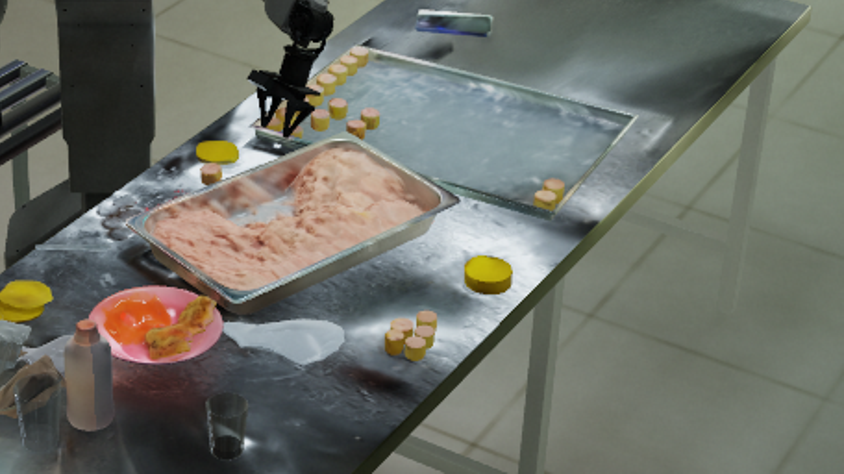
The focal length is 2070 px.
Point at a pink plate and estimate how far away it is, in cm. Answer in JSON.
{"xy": [137, 308], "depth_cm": 351.6}
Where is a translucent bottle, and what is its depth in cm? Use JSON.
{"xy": [99, 363], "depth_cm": 319.8}
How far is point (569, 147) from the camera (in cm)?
408.7
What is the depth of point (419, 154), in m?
4.039
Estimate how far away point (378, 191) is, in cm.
383.0
